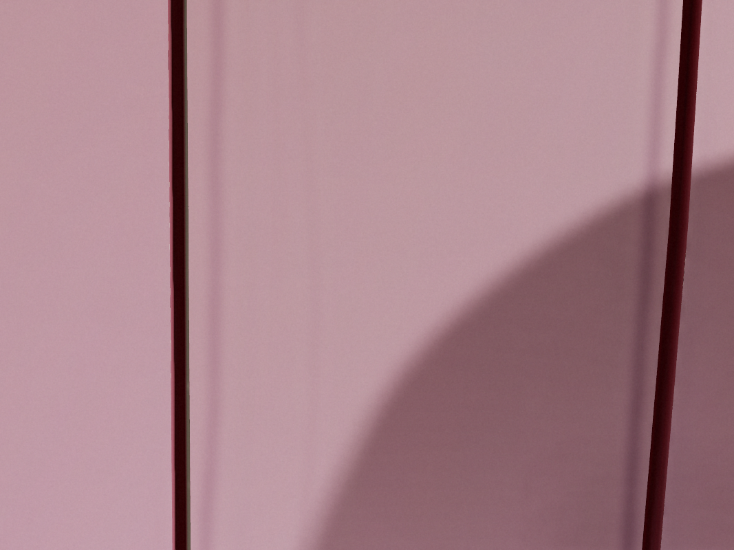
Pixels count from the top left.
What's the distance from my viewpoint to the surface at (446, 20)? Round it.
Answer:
13 cm from the camera.
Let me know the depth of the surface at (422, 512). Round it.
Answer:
Roughly 13 cm.
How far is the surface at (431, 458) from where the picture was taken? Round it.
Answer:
It's roughly 13 cm from the lens.
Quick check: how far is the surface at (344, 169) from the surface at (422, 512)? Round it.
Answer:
Around 5 cm.
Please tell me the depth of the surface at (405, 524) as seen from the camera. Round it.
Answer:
It's roughly 13 cm from the lens.
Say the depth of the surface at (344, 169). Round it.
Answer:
It's roughly 13 cm from the lens.
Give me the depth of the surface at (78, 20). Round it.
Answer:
Close to 13 cm.
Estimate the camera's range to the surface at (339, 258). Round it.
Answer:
It's roughly 13 cm from the lens.
